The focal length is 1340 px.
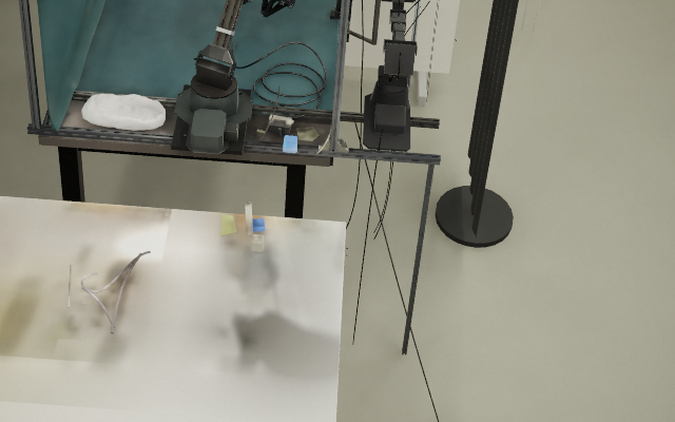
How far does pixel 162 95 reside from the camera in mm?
3646

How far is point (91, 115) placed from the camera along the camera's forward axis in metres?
3.505

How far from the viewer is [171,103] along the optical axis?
3599mm

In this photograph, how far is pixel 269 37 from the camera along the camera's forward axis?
388.9cm

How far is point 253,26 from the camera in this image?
3925 mm

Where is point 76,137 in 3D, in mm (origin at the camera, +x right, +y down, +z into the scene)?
(-681, -191, 3487)

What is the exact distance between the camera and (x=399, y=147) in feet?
11.530

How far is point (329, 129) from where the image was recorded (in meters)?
3.585

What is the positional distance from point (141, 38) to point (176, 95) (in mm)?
291

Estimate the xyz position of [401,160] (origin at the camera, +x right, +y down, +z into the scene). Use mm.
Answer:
(167, -131, 3495)

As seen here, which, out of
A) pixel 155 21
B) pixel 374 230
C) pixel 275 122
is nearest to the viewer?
pixel 275 122

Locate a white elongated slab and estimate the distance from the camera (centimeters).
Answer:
(142, 110), 350.6 centimeters

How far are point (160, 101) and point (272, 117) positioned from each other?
351 mm

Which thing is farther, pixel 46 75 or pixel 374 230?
pixel 374 230

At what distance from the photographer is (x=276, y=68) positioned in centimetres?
377.7

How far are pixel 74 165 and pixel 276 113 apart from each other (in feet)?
1.847

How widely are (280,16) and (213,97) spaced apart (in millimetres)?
589

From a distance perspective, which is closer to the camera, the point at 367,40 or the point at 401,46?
the point at 401,46
